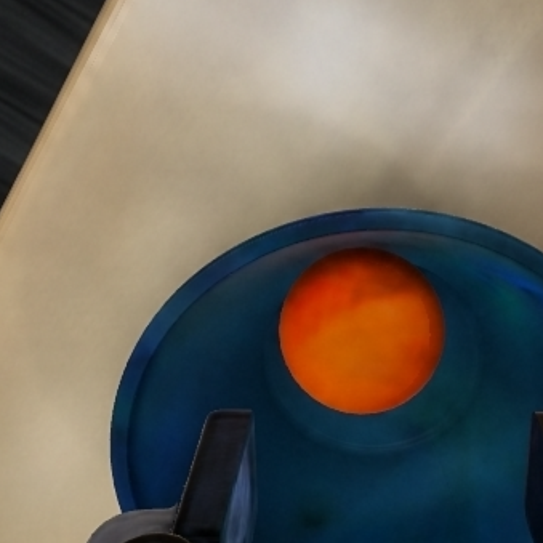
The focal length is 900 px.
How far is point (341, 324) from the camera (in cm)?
19.2
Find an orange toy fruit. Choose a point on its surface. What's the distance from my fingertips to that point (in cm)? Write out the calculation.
Where the fingertips would meet: at (391, 447), depth ≈ 16.0 cm
Orange toy fruit: at (366, 321), depth ≈ 19.1 cm
Ahead = object depth - fingertip depth = 19.1 - 16.0 = 3.1 cm
Right of the fingertips ≈ -0.4 cm
Down from the fingertips ≈ -2.2 cm
Straight-line distance = √(ahead² + right² + down²) = √(3.1² + (-0.4)² + (-2.2)²) = 3.8 cm
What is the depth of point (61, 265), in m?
0.240
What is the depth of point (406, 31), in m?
0.217
